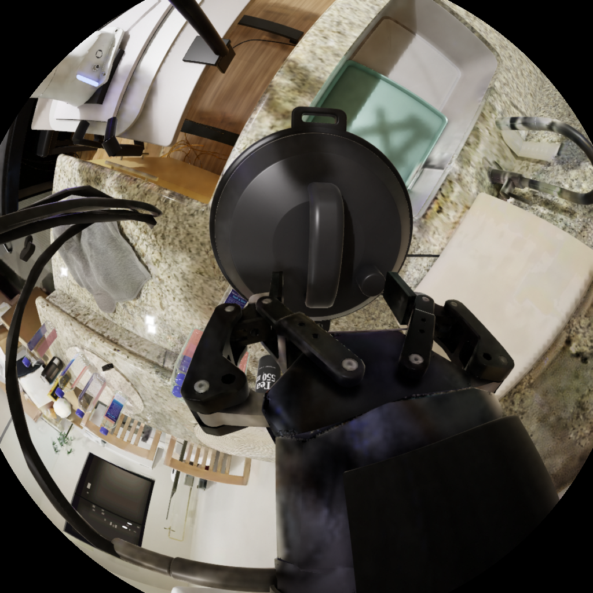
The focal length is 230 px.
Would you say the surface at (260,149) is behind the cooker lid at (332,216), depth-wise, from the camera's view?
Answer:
Yep.
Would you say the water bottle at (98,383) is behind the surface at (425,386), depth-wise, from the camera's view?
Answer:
Yep.
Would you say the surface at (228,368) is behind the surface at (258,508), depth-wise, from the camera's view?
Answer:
Nope.
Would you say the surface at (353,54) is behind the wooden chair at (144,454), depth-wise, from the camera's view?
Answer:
Nope.
